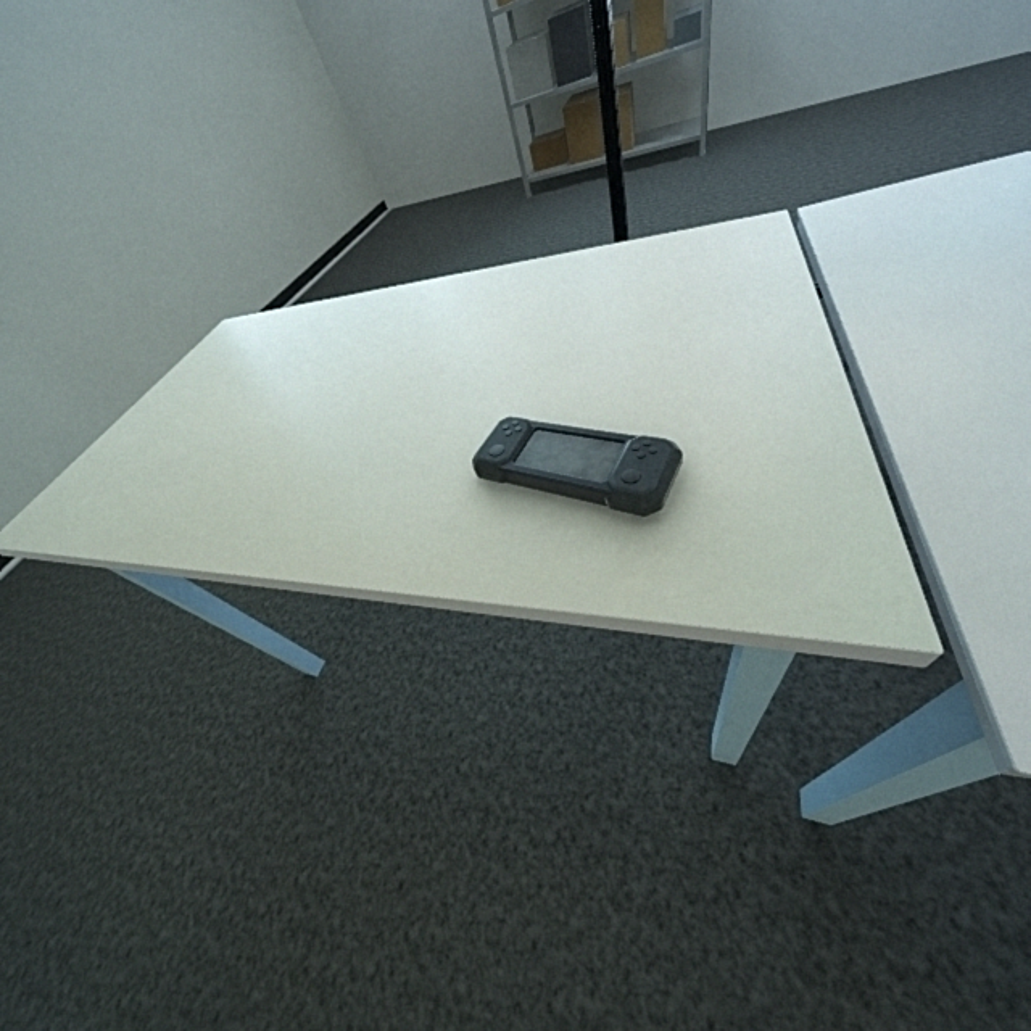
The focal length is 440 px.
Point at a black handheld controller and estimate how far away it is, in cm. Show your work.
Location: (600, 467)
Edge pixels: (486, 439), (674, 482)
Apparent span = √((674 - 486)² + (482 - 439)²) = 193 px
True span ≈ 19.8 cm
Distance from the camera = focal length · true span / apparent span = 440 · 19.8 / 193 = 45.1 cm
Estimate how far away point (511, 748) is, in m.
1.006
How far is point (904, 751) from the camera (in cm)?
43.7
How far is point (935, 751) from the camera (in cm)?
38.3
